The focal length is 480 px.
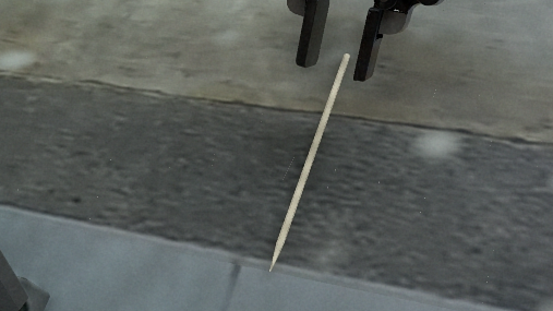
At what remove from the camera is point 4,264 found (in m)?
0.20

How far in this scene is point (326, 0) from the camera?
260mm

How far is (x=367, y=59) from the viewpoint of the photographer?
0.25 m

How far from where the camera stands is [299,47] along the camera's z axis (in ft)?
0.85

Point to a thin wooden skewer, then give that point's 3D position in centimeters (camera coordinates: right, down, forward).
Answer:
(281, 237), at (0.3, 4.1, 23.7)

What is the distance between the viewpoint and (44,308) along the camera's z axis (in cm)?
23.2

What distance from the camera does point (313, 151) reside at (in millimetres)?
264
